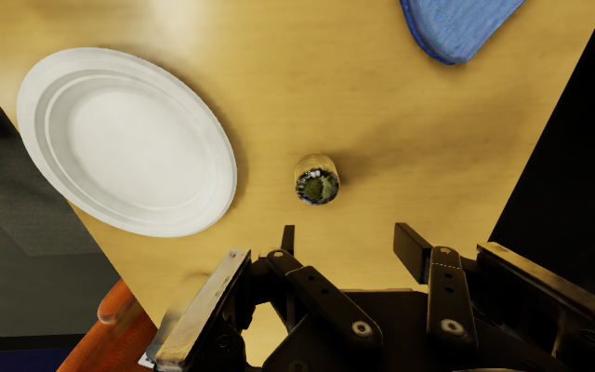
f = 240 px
- the white plate at 166,152 z distance from camera: 21 cm
- the surface at 314,262 z distance from camera: 30 cm
- the surface at 433,335 depth estimate: 7 cm
- sensor-to-surface at 461,68 distance: 18 cm
